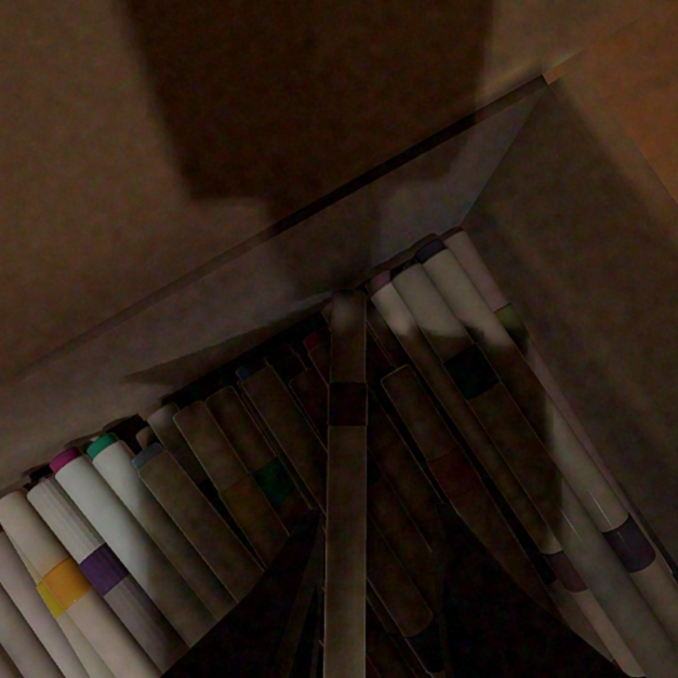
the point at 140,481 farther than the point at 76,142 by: 8 cm
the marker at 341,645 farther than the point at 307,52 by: 6 cm
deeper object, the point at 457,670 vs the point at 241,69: the point at 457,670
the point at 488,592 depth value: 7 cm
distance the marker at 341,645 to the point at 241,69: 13 cm
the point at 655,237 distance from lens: 7 cm
